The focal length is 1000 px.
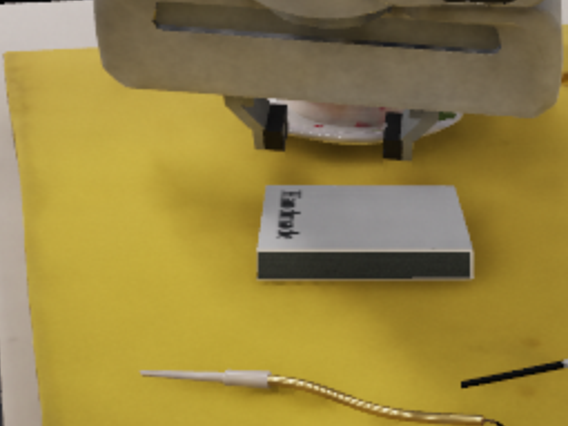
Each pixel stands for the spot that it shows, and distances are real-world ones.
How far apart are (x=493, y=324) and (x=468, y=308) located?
14 millimetres

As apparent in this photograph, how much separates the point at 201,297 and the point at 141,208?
0.090 m

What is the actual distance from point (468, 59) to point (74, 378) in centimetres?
20.3

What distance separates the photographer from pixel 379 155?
0.519 meters

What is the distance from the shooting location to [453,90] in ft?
1.408

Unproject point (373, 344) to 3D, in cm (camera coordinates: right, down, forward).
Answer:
(3.2, 4.6, 35.0)

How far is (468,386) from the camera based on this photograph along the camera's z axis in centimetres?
32.4

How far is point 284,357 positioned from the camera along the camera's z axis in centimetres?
34.4

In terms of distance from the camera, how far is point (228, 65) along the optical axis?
0.439m

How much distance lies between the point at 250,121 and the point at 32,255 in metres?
0.120

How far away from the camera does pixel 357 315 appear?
36.8cm

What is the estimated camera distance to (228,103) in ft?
1.540

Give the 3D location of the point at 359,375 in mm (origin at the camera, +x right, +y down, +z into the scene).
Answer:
(26, 54, 332)

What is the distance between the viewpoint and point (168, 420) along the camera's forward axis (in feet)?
1.027

